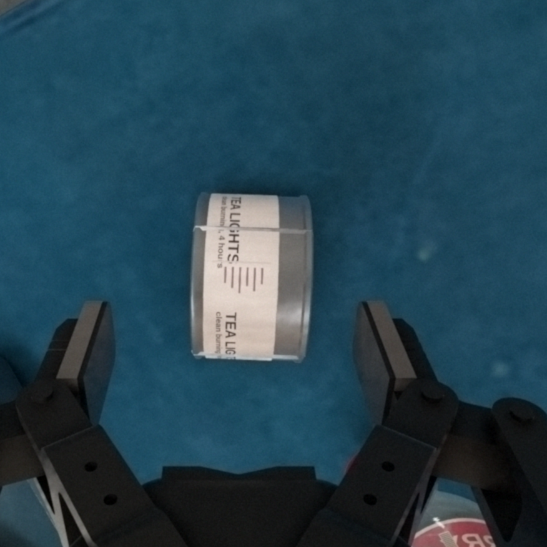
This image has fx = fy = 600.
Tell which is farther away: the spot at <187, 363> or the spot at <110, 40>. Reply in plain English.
I think the spot at <187, 363>.
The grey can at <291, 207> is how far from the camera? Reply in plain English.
197 millimeters from the camera.
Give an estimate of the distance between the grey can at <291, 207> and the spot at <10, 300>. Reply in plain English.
Best guess: 128 millimeters.
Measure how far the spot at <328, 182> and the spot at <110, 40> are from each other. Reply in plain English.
The distance is about 97 millimeters.
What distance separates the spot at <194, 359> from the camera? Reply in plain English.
253 millimeters, roughly.
